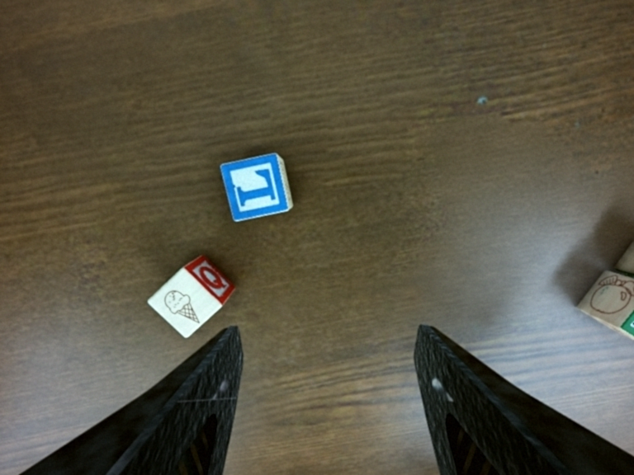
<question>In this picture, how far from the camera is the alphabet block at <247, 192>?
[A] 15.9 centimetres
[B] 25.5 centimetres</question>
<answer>[A]</answer>
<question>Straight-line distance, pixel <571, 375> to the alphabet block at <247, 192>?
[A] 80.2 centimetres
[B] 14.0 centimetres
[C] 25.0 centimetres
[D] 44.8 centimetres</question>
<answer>[C]</answer>
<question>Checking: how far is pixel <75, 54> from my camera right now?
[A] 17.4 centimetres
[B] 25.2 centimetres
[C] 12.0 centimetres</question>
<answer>[A]</answer>
